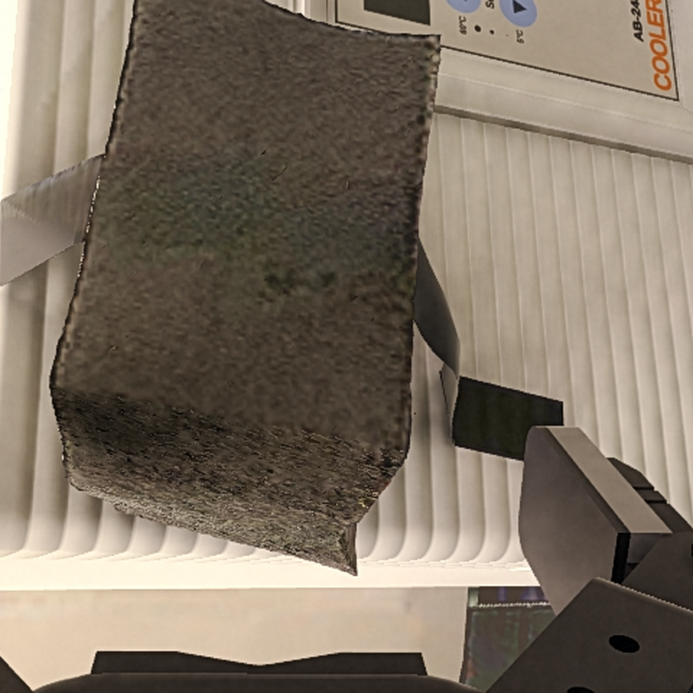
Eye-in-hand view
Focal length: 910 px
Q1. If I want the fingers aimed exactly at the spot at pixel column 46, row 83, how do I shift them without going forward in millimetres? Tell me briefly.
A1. 53 millimeters to the left and 59 millimeters up.

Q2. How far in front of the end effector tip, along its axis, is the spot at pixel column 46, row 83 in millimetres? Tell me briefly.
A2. 99 millimeters.

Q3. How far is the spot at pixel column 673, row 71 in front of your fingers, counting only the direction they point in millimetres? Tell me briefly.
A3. Estimated 178 millimeters.

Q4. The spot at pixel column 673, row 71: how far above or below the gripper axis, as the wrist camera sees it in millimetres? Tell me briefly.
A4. 62 millimeters up in the tool frame.

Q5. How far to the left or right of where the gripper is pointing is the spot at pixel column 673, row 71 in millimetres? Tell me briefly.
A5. Close to 139 millimeters to the right.

